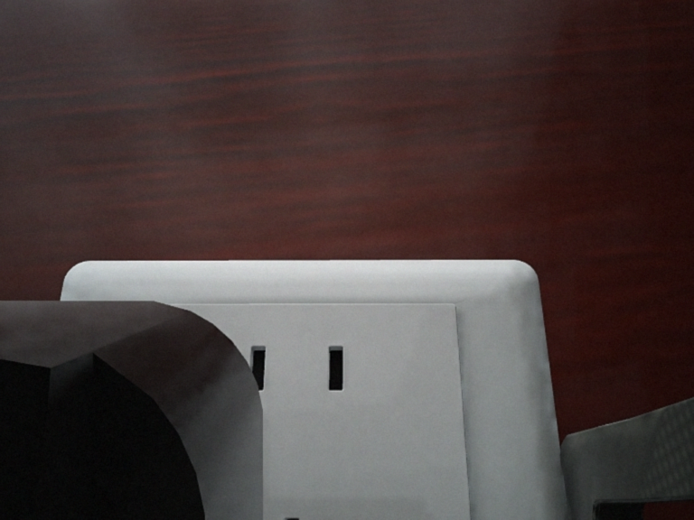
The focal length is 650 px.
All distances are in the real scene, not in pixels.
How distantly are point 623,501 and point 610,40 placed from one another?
0.189 metres

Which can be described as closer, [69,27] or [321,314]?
[321,314]

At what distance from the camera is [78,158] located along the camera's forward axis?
209 millimetres

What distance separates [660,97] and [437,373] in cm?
16.1

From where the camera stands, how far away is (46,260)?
0.639 feet

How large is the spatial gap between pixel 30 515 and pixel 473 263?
0.313 ft

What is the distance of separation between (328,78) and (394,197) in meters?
0.051

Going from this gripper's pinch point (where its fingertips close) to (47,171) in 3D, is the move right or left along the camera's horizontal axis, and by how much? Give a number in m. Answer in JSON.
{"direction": "left", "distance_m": 0.087}

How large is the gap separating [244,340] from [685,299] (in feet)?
0.463

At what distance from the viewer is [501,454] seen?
0.335ft

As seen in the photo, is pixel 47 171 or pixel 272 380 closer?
pixel 272 380

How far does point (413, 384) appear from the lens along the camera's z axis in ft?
0.346

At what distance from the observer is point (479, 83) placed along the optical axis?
221mm

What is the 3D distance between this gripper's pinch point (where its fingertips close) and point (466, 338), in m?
0.036

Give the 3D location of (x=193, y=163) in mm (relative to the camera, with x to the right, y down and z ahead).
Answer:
(-49, -31, 208)

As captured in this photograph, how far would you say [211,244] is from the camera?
19.7 centimetres

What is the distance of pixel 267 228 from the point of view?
0.199 meters

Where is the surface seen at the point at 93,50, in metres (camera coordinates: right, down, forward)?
(-0.088, -0.073, 0.226)

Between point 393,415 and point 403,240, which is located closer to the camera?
point 393,415

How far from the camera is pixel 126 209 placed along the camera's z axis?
0.661 ft

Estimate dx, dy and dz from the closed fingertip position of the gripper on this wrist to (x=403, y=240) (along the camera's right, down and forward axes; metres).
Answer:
(0.026, -0.042, 0.091)

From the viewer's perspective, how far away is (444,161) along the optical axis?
20.8cm

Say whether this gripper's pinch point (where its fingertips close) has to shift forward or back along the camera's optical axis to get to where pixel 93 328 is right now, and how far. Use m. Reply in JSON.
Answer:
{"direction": "back", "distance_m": 0.084}

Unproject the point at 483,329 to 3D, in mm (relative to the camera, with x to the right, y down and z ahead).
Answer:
(23, 12, 110)

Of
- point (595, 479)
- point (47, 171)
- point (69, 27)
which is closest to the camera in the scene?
point (595, 479)

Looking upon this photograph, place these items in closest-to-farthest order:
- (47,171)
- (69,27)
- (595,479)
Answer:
(595,479)
(47,171)
(69,27)

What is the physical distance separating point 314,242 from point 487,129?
2.72 inches
